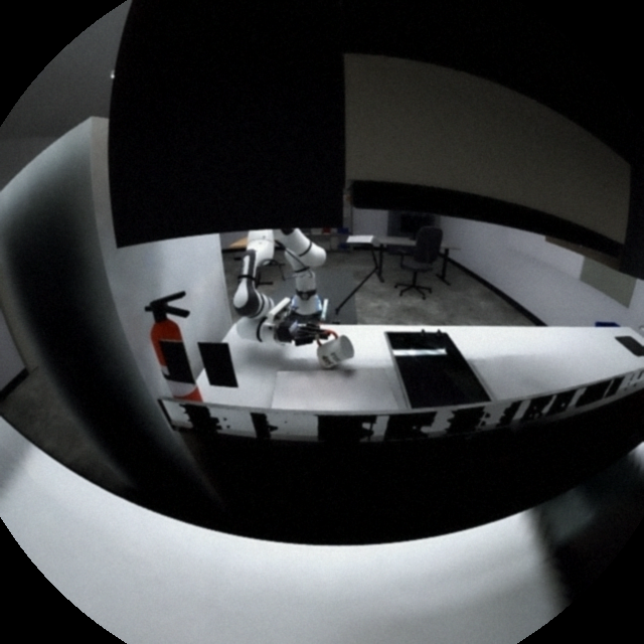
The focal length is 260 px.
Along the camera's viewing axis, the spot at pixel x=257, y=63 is 0.252 m out.
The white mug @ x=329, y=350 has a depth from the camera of 0.832 m.
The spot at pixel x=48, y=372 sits 0.651 m from the camera.
